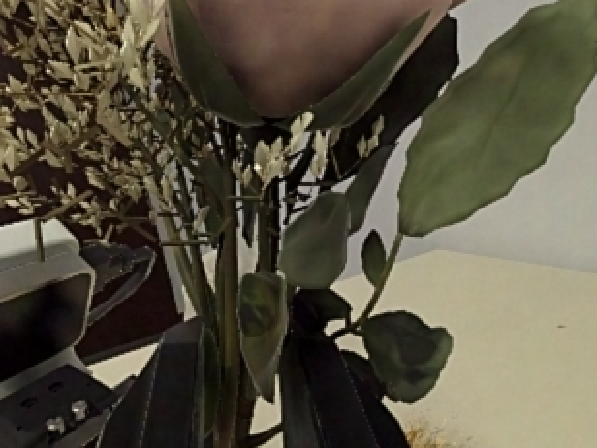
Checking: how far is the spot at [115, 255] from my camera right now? about 152 mm
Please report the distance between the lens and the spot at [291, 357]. about 75 mm
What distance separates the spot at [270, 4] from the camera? about 47 mm
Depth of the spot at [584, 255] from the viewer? about 633 mm
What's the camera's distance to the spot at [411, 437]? about 299 mm
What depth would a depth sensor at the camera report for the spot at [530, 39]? about 69 mm
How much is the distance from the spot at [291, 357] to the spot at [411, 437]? about 270 mm
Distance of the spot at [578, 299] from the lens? about 545 mm
